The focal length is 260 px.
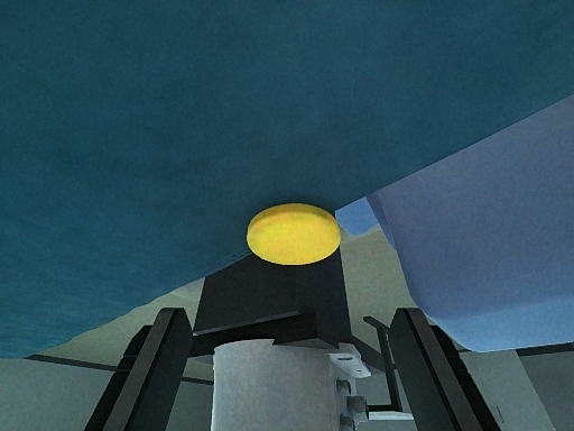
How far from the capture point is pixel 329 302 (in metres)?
0.306

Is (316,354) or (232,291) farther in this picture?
(232,291)

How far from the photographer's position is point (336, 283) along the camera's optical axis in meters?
0.351

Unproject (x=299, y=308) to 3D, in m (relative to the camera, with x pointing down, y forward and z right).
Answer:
(0.088, 0.243, 0.012)

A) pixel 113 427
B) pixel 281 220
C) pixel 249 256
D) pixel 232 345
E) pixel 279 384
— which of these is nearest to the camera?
pixel 113 427

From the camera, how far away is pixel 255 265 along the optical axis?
11.80 inches

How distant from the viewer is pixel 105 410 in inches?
2.67

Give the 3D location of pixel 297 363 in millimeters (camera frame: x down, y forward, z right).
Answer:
(137, 238, 10)

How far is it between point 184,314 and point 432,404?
0.082m

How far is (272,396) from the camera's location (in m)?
0.223

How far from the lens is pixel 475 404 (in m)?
0.069

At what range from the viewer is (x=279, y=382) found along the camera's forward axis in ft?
0.751

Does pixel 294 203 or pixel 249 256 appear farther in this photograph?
pixel 249 256

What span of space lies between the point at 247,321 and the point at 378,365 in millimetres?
196

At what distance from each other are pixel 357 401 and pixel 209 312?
0.622 ft

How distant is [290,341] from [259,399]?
5.4 centimetres

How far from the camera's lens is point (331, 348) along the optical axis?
0.248 m
